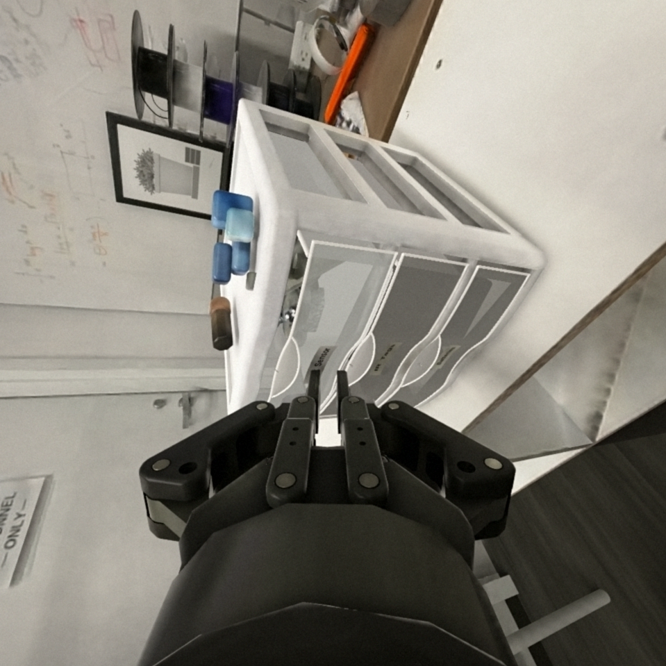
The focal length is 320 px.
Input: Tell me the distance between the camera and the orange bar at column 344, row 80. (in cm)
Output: ~61.6 cm.
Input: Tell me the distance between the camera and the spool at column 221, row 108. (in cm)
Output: ~76.0 cm.
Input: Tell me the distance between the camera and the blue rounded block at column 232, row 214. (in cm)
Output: ~16.7 cm.
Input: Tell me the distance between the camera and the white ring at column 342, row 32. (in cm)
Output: ~58.9 cm.
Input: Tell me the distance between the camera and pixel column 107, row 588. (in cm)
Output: ~87.2 cm.
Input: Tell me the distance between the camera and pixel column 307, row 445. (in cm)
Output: ~11.4 cm.
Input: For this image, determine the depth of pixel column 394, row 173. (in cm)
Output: ~24.1 cm.
